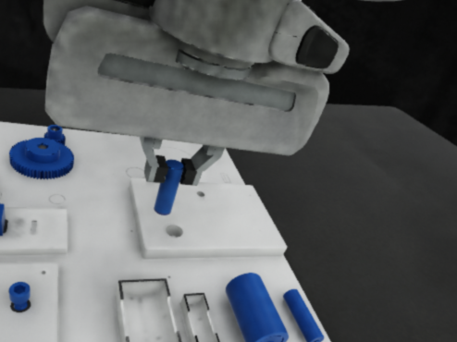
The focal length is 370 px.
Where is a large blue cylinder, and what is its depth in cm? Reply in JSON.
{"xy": [262, 309], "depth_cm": 29.0}
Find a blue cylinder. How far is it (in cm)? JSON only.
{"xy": [170, 189], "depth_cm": 31.7}
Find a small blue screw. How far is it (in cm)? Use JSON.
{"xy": [18, 288], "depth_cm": 25.5}
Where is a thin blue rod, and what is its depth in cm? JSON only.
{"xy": [312, 327], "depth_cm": 31.5}
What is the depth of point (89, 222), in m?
0.35
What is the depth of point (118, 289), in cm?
28.5
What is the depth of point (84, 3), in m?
0.21
